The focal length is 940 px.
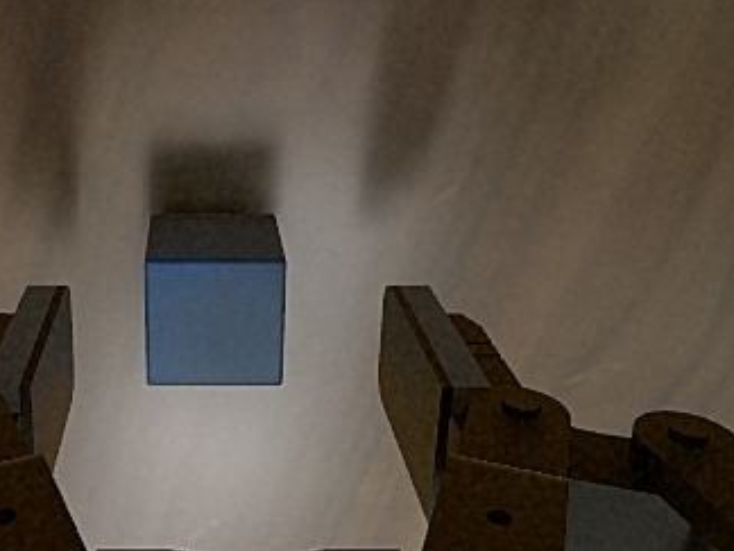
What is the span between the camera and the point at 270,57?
0.575ft

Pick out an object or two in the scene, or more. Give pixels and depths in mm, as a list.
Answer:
- blue block [193,343]: 168 mm

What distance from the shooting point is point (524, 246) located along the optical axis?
200 mm

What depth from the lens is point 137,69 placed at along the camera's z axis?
6.75 inches

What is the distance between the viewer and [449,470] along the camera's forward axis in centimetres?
10.2

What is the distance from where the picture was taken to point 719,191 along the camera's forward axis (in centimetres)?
20.2

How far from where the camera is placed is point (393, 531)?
22.3cm

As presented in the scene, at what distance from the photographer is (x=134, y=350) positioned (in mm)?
194

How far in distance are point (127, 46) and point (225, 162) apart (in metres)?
0.029

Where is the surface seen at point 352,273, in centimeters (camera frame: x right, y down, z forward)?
(-0.4, -0.1, 19.6)

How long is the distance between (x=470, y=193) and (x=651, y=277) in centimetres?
4.3

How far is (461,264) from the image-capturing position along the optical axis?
199 millimetres

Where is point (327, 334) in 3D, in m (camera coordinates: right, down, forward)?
(-0.009, 0.012, 0.201)
